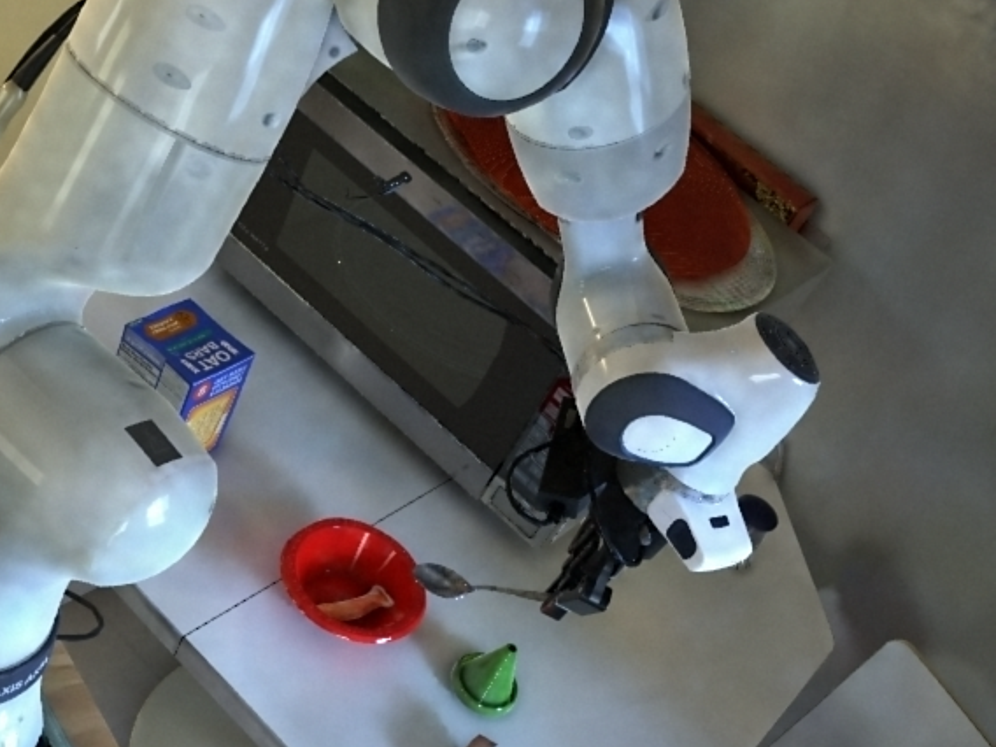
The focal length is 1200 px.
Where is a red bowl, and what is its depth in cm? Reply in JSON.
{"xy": [314, 576], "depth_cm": 120.4}
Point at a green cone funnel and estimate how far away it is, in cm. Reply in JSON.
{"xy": [488, 672], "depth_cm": 115.9}
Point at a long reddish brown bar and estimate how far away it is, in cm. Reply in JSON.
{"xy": [795, 202], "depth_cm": 148.3}
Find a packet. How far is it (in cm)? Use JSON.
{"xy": [377, 600], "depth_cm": 119.5}
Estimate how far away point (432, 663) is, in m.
1.192
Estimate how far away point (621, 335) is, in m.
0.877
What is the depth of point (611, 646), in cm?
131.2
